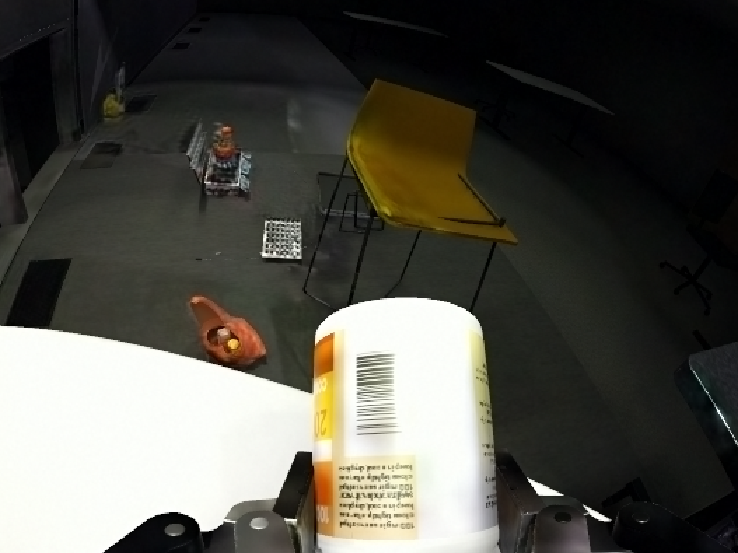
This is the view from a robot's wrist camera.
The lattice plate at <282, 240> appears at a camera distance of 1.92 m.
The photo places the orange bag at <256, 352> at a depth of 1.36 m.
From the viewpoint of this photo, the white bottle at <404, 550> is 0.08 m away.
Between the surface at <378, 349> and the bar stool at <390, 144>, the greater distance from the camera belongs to the bar stool at <390, 144>.
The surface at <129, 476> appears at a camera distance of 0.13 m.
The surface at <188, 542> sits 0.06 m from the camera.
